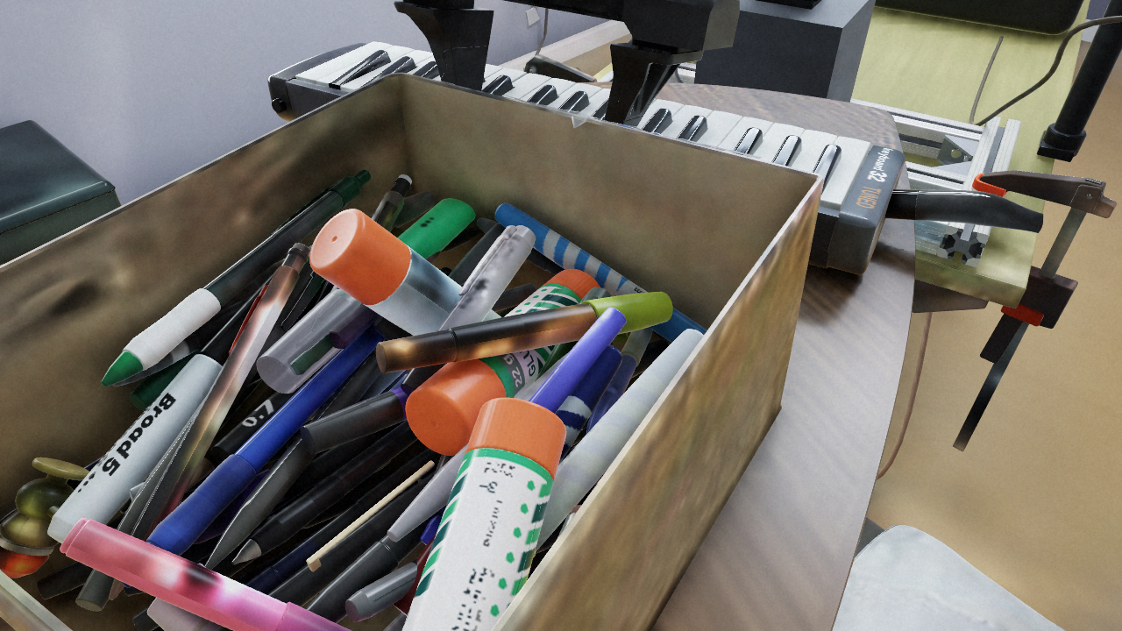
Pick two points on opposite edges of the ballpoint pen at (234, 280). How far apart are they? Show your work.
Physical span: about 13.7 cm
Opposite edges: (101, 384), (370, 175)
Span in pixels = sqrt((370 - 101)^2 + (384 - 175)^2) = 341 px
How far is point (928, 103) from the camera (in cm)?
103.1
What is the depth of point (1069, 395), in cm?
166.4
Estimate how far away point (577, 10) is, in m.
0.379
